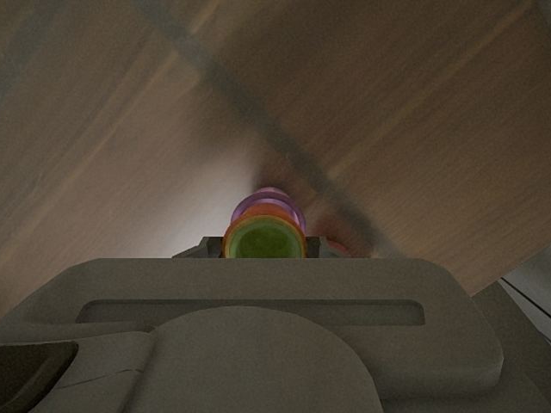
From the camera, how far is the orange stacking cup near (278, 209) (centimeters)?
21.8cm
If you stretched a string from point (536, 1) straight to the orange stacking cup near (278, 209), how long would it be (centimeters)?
26.5cm
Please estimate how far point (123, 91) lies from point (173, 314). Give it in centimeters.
21.8cm
